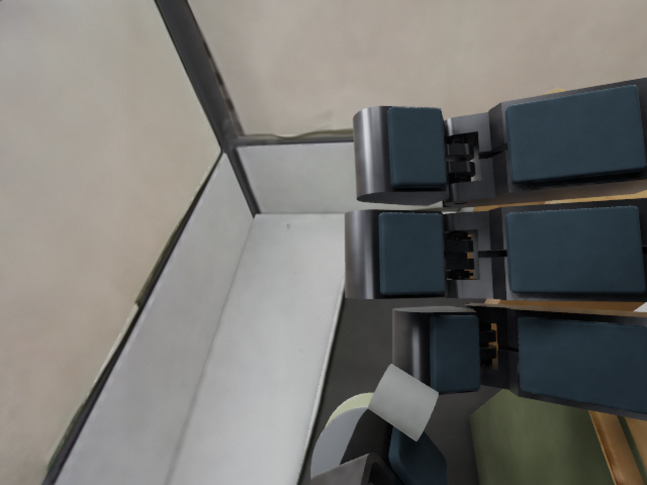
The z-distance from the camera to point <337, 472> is 7.8 cm.
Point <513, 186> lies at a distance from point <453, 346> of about 4.9 cm.
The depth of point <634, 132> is 7.5 cm.
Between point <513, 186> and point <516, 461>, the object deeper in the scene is point <516, 461>.
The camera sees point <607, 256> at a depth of 7.7 cm.
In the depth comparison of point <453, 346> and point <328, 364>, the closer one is point <453, 346>.
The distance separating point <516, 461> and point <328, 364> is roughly 19.1 cm.
